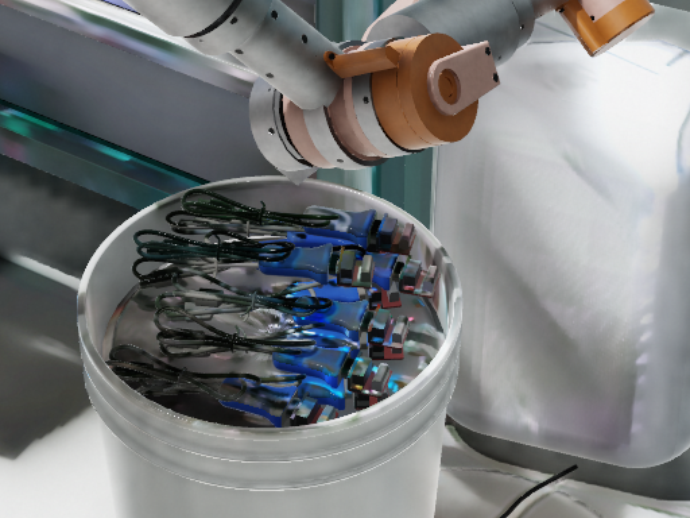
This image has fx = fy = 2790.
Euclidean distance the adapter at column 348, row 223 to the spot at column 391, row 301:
0.07 metres
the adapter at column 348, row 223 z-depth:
2.18 metres
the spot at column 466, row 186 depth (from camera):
2.27 metres
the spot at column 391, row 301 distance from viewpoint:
2.17 metres
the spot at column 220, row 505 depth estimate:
2.09 metres
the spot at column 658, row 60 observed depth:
2.21 metres
